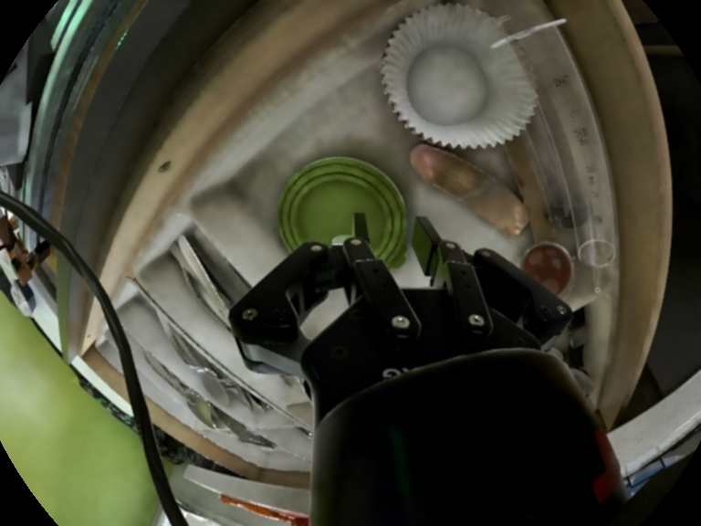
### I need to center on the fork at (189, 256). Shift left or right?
left

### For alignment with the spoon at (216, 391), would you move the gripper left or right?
left

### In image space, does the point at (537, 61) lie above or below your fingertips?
above

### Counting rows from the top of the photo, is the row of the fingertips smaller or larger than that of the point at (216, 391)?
smaller

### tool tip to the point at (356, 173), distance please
4.1 cm

